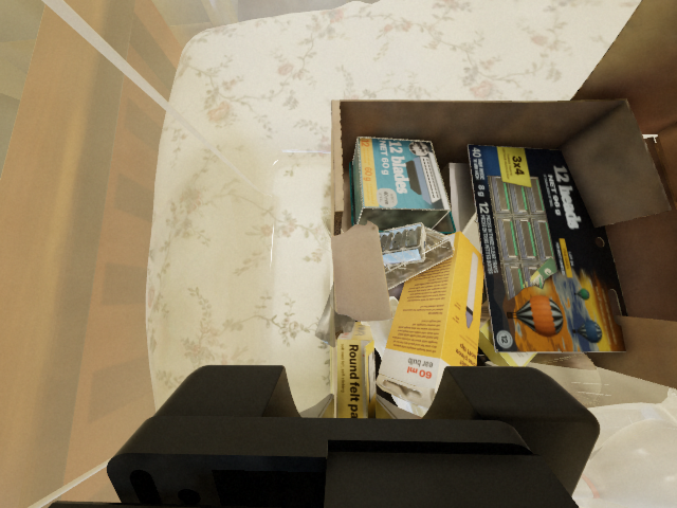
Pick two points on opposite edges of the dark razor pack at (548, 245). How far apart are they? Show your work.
Real size ≈ 19.9 cm
Edges: (536, 148), (563, 352)
Size in pixels = sqrt((563 - 536)^2 + (352 - 148)^2) = 206 px
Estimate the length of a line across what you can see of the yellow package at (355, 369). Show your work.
Real size ≈ 2.4 cm
Edges: (337, 370), (375, 369)
Size in pixels = sqrt((375 - 337)^2 + (370 - 369)^2) = 38 px
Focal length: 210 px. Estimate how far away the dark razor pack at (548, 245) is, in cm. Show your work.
Depth = focal length * real size / size in pixels = 210 * 19.9 / 206 = 20.3 cm
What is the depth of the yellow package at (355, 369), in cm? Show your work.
Depth = focal length * real size / size in pixels = 210 * 2.4 / 38 = 13.3 cm
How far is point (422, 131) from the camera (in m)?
0.20
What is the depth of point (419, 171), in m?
0.20
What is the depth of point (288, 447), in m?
0.03
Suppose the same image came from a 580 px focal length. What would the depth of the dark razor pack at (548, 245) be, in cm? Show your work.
Depth = focal length * real size / size in pixels = 580 * 19.9 / 206 = 56.0 cm
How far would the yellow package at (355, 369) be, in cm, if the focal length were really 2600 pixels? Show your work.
Depth = focal length * real size / size in pixels = 2600 * 2.4 / 38 = 164.2 cm
